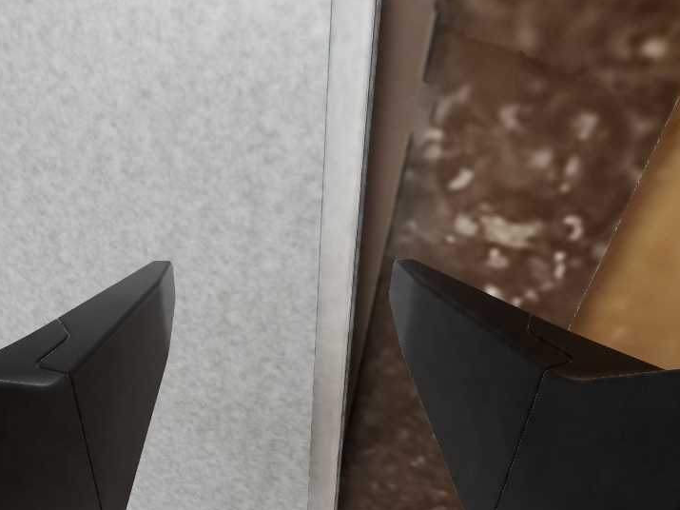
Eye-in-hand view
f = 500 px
**Which is more close to camera, the point at (300,475) or the point at (92,447)? Reply in plain English.**
Looks like the point at (92,447).

**Is the separation between the point at (234,420) and the camera under 12 centimeters? Answer yes or no.**
No

**Quick one: depth of the point at (111,179)? A rough figure will do. Reply in plain English.**
Roughly 14 centimeters from the viewpoint.

**What is the distance between the point at (233,413) and the point at (111,179), measured point to point? A rough figure will do. Reply in plain English.**
They're about 9 centimeters apart.

**Please compare the point at (552,199) and the point at (233,413) and say which is nearer to the camera. Reply in plain English.**
The point at (552,199) is closer to the camera.

**Please report the distance between the lens and the point at (344,294). A rough figure will do. Reply in plain English.**
Approximately 15 centimeters.

**Calculate the distance from the point at (344,294) to the point at (300,475). A rough figure will do. Reply in plain English.**
8 centimeters

**what's the real distance the point at (234,420) to the point at (92,447)
A rough figure will do. Reply in plain English.**
About 12 centimeters, straight-line.

